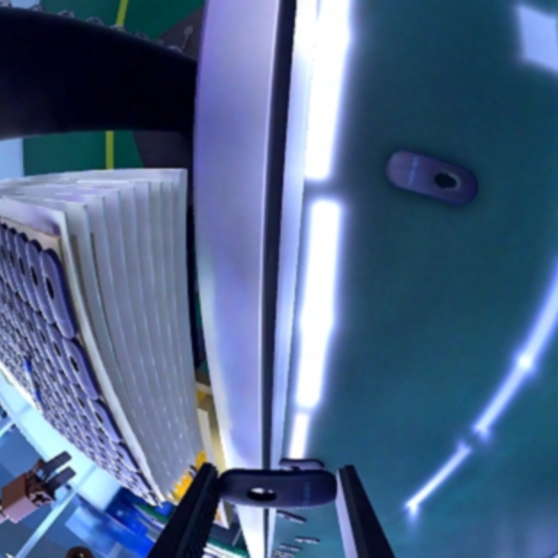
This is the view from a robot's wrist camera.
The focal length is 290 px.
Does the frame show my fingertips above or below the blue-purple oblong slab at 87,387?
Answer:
below
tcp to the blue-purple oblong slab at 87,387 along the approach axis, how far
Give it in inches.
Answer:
approximately 1.5 in
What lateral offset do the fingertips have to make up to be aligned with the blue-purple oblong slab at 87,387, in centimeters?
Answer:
left 13.2 cm
